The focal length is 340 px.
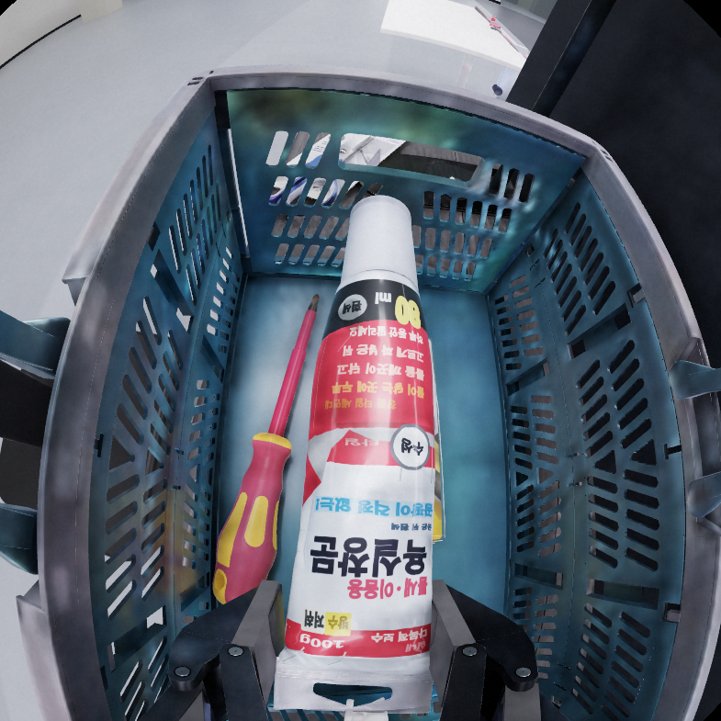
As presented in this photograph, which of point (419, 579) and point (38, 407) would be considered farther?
point (38, 407)

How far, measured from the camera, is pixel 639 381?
179 millimetres

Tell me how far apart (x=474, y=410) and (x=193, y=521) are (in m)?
0.18

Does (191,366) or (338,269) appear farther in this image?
(338,269)

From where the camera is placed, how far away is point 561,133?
0.387 ft

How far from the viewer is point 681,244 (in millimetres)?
138

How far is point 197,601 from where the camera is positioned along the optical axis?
0.12m

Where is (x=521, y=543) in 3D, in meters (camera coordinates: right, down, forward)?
(0.100, 0.111, 0.174)

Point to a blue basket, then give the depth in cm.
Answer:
(470, 370), 23.0 cm

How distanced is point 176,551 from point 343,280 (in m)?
0.13

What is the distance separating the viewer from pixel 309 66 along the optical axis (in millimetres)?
104

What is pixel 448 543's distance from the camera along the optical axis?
185 mm

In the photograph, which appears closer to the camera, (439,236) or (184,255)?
(184,255)

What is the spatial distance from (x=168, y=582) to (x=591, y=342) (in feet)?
0.71

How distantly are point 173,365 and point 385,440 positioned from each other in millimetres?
83

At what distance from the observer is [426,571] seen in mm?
89

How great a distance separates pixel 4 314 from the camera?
0.04 meters

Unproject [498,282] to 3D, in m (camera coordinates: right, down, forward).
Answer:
(0.102, -0.058, 0.236)
